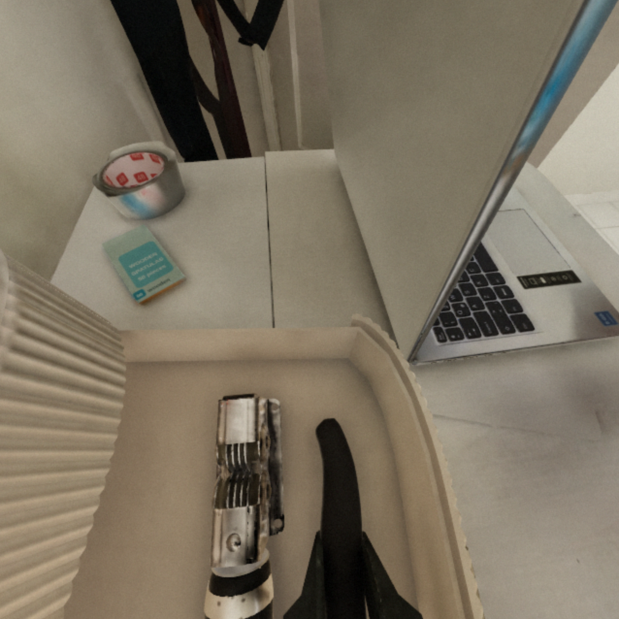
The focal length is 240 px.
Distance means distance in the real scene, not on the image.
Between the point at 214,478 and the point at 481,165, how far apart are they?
0.591 ft

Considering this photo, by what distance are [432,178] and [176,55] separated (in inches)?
28.22

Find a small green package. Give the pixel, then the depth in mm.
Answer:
(131,263), 307 mm

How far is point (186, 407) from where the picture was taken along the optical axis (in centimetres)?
14.7

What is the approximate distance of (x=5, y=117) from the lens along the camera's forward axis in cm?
32.3

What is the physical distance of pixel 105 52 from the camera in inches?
21.03

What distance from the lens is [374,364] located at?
0.134 m

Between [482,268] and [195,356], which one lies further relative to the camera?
[482,268]

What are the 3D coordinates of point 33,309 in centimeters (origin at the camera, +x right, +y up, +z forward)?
(-8.9, -0.2, 8.2)

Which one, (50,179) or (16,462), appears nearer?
(16,462)

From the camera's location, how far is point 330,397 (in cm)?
14.8

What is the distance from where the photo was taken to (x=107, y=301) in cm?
28.9

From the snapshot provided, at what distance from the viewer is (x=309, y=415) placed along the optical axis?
0.468ft

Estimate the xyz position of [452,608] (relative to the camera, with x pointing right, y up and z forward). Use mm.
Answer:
(50, -104, 72)

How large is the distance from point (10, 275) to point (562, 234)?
20.34 inches

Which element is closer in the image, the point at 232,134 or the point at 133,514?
the point at 133,514

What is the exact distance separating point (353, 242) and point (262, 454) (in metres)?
0.283

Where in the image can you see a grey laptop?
[445,210]

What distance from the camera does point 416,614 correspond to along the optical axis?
61 millimetres
